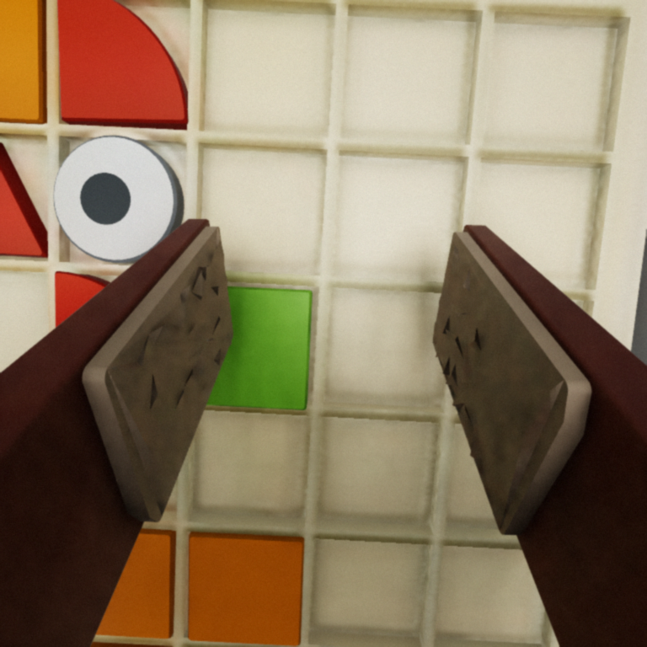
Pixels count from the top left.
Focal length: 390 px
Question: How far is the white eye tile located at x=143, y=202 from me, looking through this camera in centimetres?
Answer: 8.2

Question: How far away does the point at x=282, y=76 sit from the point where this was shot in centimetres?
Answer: 8.4

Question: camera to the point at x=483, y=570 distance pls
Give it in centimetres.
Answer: 9.3

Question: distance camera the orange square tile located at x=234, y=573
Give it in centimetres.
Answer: 8.9

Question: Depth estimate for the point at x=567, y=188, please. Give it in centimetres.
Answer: 8.5

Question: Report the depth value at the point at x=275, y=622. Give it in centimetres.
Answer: 9.0

